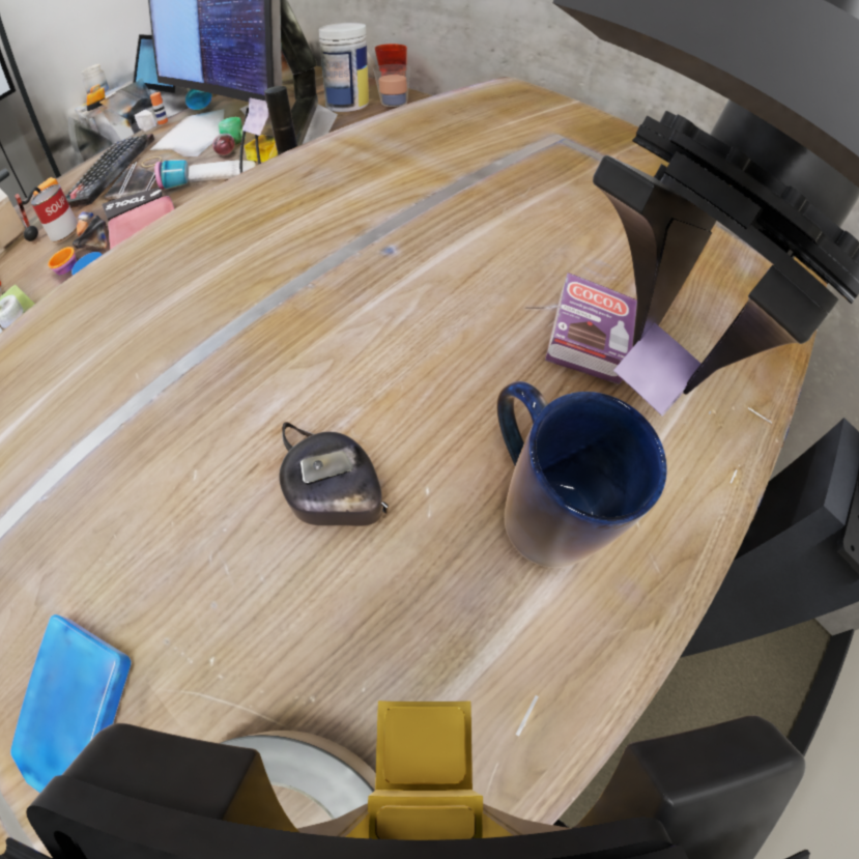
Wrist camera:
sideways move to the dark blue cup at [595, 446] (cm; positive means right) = 12
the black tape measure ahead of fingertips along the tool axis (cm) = 21
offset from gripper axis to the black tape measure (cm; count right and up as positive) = [-5, 7]
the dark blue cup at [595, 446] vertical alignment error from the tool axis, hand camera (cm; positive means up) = 9
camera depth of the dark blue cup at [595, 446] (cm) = 31
